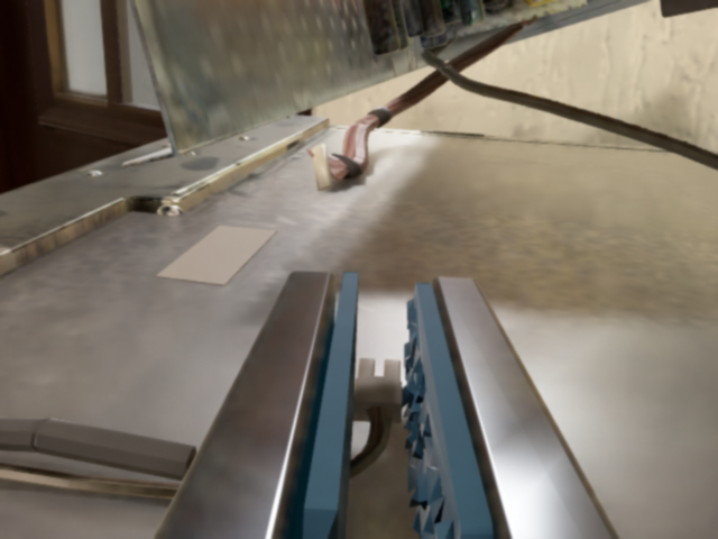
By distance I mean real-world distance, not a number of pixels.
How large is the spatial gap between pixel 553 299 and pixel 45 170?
1218 millimetres

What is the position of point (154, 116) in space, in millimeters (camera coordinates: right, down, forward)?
(-287, -214, 1005)

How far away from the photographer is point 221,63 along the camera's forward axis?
130mm

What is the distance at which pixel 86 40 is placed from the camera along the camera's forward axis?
108.2cm

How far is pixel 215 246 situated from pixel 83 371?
0.071 meters

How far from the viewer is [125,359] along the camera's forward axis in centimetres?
12.6

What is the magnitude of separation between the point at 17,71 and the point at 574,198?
46.61 inches

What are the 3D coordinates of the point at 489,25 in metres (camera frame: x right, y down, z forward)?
(0.051, -0.095, 0.279)

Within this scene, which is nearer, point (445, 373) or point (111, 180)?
point (445, 373)

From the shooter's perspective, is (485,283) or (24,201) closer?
(485,283)

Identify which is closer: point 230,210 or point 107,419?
point 107,419

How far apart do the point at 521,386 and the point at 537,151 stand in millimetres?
308

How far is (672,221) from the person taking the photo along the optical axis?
0.232 metres

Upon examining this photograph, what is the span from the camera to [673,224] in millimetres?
230

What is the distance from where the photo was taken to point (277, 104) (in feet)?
0.508

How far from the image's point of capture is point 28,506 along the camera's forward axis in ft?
0.289

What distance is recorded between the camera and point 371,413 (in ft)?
0.309
